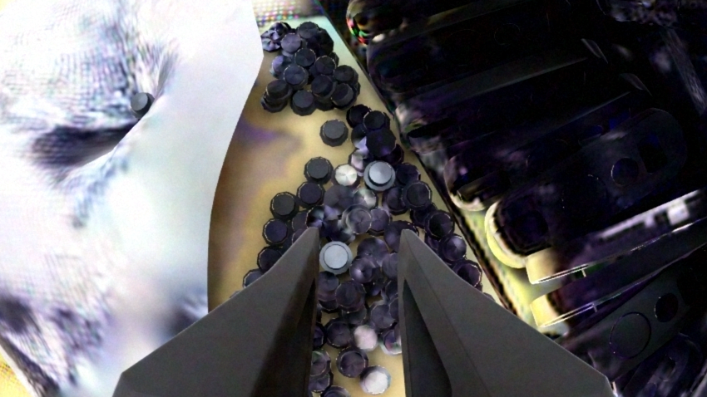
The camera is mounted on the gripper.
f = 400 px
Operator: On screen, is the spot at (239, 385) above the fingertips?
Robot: no
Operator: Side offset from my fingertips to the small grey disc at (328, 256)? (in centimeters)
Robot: 1.2 to the left
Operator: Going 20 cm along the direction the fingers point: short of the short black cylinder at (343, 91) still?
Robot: no
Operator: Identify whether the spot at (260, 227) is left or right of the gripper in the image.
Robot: left
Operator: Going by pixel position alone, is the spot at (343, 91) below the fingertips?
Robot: no
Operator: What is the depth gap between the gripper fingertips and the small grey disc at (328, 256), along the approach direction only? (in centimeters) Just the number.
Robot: 2.4
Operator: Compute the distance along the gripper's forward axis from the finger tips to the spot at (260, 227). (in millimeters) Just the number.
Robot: 40
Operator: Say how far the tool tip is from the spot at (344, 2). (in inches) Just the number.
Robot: 5.1
